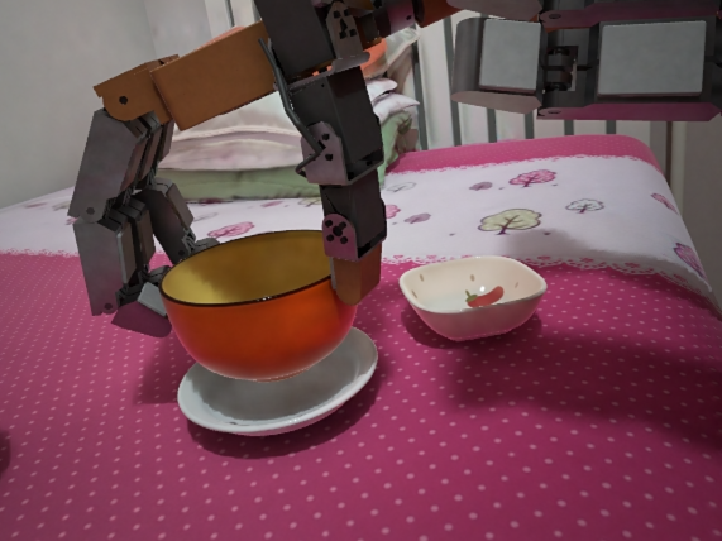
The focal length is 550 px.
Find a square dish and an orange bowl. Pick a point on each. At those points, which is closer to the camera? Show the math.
Square dish: at (450, 286), depth ≈ 47.6 cm
Orange bowl: at (218, 291), depth ≈ 40.4 cm
Compare the depths: 40.4 < 47.6
Closer to the camera: orange bowl
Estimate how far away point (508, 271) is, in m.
0.46
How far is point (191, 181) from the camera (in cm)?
112.9
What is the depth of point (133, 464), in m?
0.34
